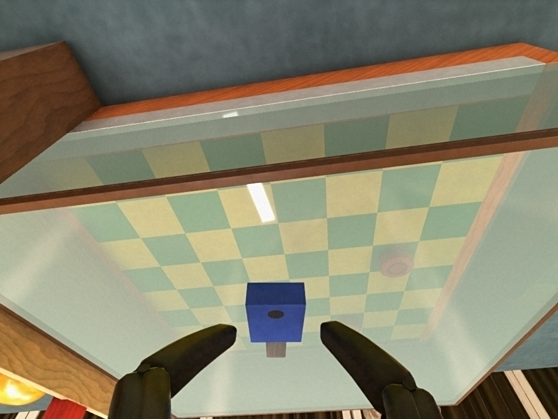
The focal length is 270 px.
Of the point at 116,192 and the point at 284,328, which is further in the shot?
the point at 284,328

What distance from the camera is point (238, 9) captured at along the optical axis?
14.6 cm

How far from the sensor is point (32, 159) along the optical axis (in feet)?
0.417

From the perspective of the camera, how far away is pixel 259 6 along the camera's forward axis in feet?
0.476

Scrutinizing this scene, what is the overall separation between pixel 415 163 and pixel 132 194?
0.098 meters

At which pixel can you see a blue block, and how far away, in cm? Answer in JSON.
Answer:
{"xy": [286, 315], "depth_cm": 13.0}

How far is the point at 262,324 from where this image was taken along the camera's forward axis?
136 mm

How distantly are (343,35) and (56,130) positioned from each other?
0.164 meters

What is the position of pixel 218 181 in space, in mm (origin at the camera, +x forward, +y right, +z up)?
(93, -21, 9)

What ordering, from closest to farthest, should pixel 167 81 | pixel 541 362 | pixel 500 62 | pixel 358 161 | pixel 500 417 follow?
1. pixel 358 161
2. pixel 500 62
3. pixel 167 81
4. pixel 541 362
5. pixel 500 417

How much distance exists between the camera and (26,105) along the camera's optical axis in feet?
0.417

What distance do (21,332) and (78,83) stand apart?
0.149m

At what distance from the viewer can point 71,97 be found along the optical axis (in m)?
0.154

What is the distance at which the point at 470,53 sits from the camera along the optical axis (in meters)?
0.154

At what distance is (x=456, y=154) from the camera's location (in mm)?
87

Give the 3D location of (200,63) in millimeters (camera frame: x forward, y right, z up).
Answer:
(163, -47, 88)

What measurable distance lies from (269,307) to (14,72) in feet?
0.522

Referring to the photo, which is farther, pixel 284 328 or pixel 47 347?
pixel 47 347
